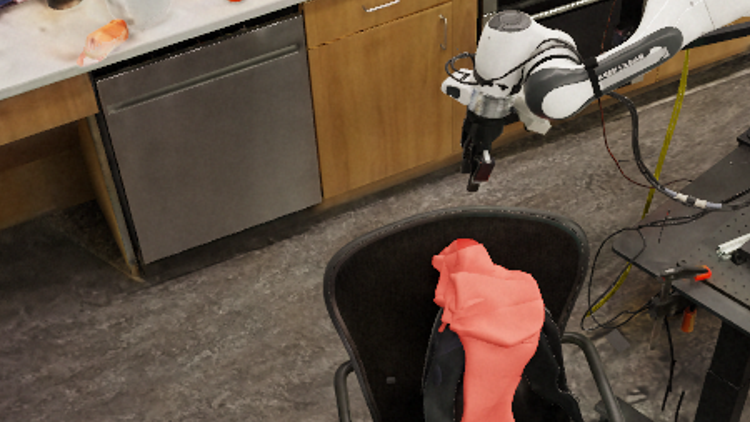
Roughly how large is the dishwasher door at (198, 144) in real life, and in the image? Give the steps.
Actual span ≈ 59.8 cm
Edges: (118, 171), (311, 108)
Span in pixels = √((311 − 118)² + (171 − 108)²) = 203 px
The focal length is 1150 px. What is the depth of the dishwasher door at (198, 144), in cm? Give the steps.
Distance = focal length × actual span ÷ span in pixels = 1150 × 59.8 ÷ 203 = 338.8 cm
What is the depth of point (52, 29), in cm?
315.2
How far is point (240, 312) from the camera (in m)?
3.538
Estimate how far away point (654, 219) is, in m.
2.536
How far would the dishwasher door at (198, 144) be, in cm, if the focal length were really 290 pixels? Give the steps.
Distance = focal length × actual span ÷ span in pixels = 290 × 59.8 ÷ 203 = 85.4 cm
